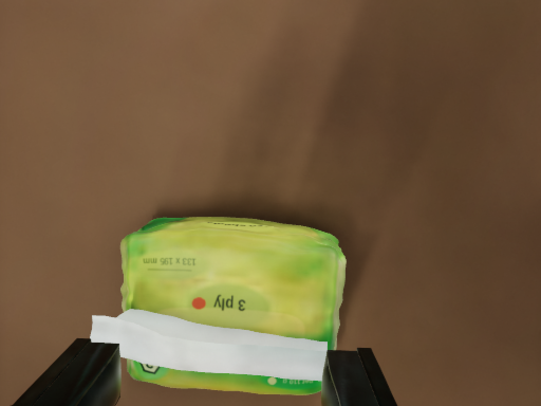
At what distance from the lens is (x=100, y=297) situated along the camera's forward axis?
13.57 inches

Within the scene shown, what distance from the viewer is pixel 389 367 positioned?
0.34m

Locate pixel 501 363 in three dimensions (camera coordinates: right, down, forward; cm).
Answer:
(16.7, 11.6, 34.0)

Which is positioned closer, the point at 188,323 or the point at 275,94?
the point at 188,323

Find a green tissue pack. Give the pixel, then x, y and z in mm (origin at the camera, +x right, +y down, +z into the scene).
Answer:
(220, 256), at (-29, 31, 275)

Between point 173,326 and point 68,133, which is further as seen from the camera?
point 68,133

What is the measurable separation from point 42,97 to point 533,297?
1.198 feet

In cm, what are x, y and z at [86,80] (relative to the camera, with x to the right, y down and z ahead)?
(-12.3, -8.2, 31.6)

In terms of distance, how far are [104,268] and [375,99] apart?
22.3 cm

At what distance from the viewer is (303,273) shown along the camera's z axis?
0.28 metres

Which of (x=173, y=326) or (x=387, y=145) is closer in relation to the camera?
(x=173, y=326)

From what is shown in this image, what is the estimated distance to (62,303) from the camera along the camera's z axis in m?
0.35

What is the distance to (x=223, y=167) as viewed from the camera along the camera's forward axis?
0.32m

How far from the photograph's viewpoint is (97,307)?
0.35m

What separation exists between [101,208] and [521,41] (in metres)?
0.30

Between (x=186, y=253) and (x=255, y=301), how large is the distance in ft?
0.16

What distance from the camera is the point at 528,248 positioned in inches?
12.75

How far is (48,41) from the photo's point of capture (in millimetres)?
312
